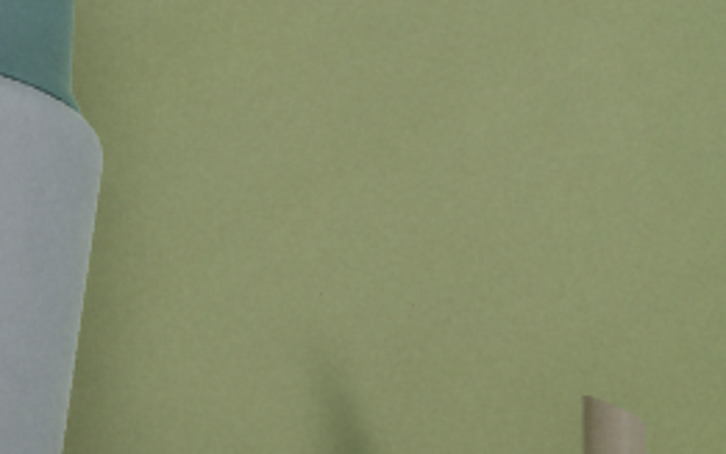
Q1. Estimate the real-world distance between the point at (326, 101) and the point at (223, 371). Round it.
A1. That's roughly 0.04 m.

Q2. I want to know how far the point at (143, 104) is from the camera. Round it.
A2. Roughly 0.22 m from the viewpoint.

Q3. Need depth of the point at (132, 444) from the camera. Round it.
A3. Close to 0.22 m.

